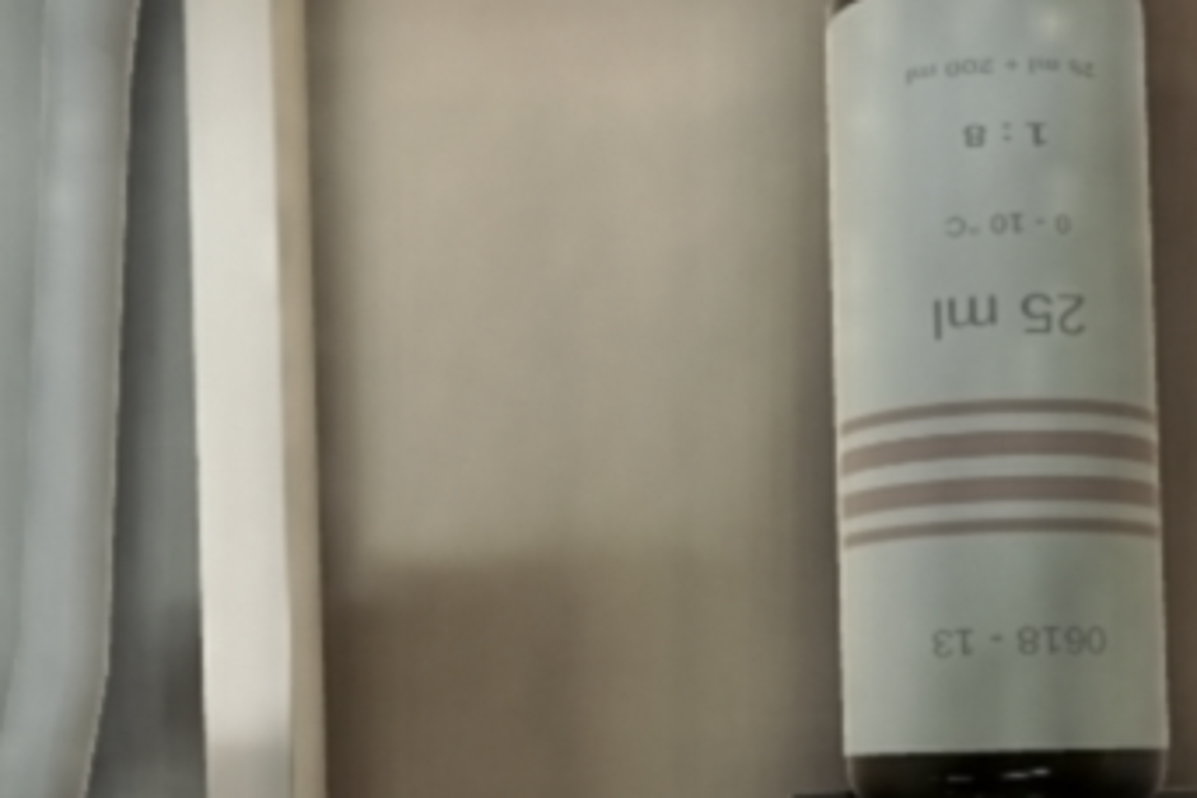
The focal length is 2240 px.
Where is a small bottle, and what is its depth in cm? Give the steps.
Position in the image: (1013, 663)
Edge pixels: (837, 382), (1154, 371)
Apparent size = √((1154 − 837)² + (382 − 371)²) = 317 px
Physical size ≈ 2.3 cm
Distance = focal length × physical size ÷ apparent size = 2240 × 2.3 ÷ 317 = 16.3 cm
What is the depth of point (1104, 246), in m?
0.160
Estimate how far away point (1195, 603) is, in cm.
18.7
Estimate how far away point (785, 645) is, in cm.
18.6
